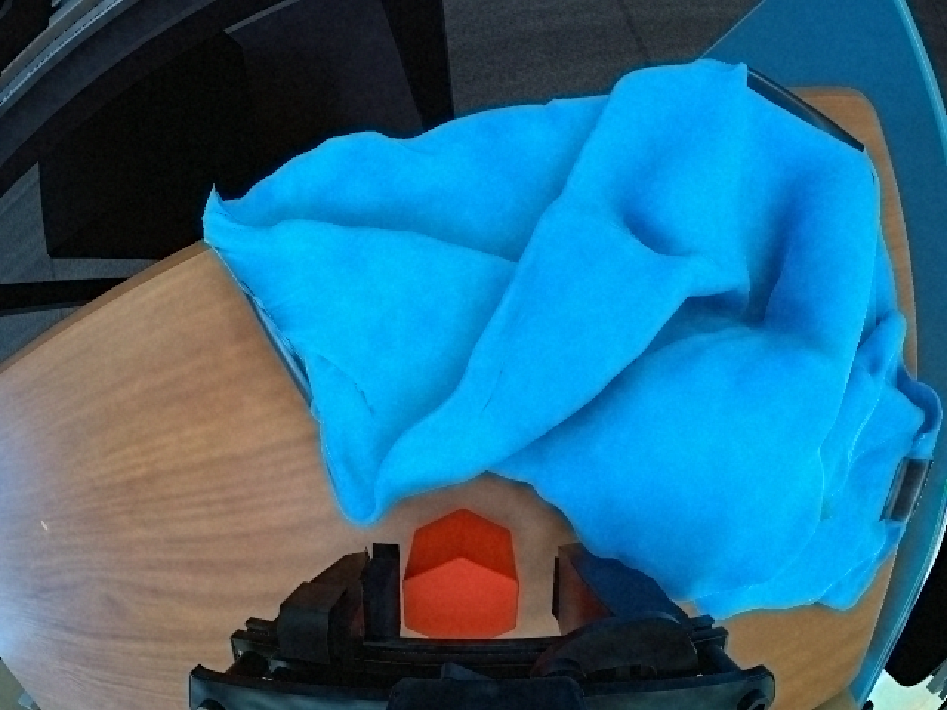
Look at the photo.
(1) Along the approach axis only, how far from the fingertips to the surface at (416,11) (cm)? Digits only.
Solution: 3.1
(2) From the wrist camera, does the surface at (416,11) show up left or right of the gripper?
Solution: left
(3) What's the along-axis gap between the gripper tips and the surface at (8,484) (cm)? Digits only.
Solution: 1.9
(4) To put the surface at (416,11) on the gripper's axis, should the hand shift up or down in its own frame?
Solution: up
